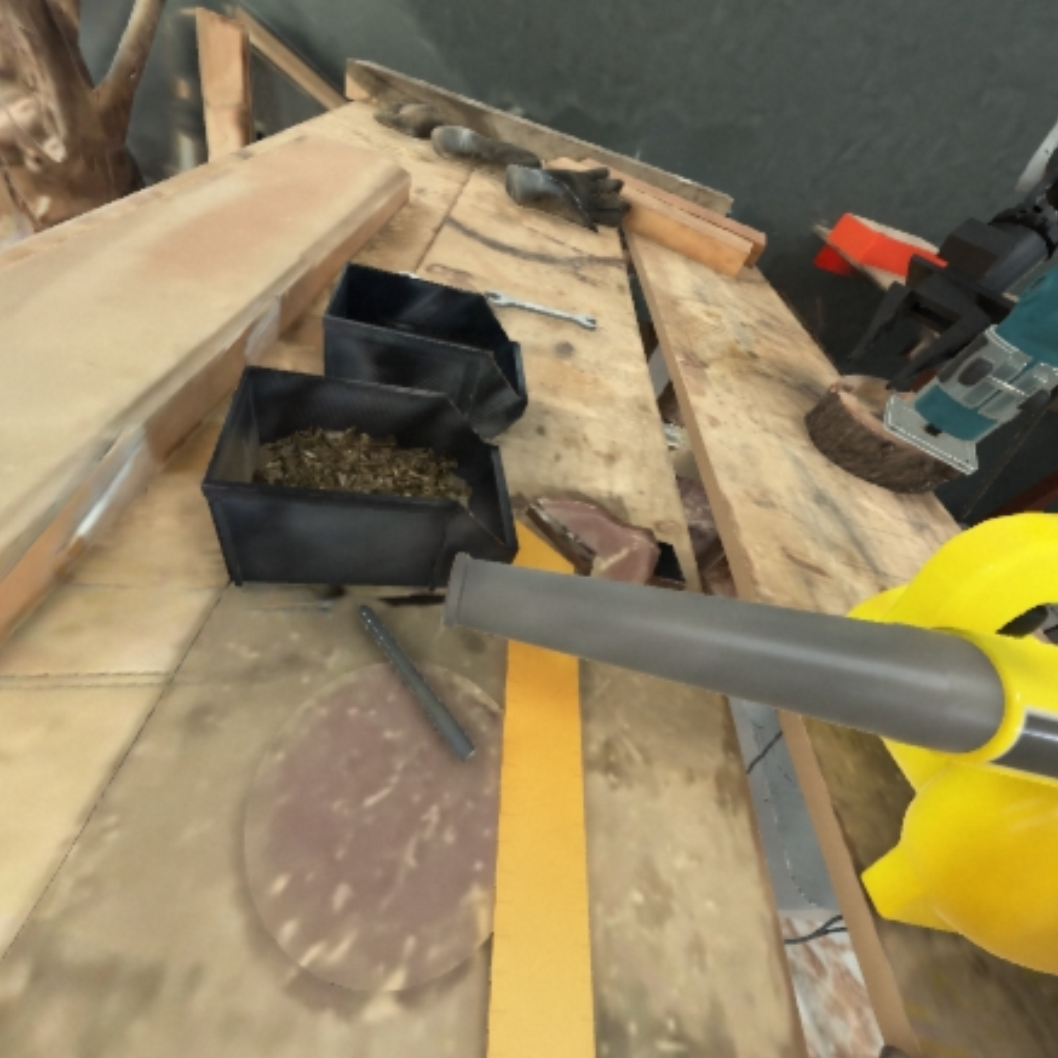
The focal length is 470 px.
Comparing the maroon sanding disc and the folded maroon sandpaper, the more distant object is the folded maroon sandpaper.
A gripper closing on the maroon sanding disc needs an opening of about 10 centimetres.
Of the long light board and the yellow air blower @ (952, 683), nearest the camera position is the yellow air blower.
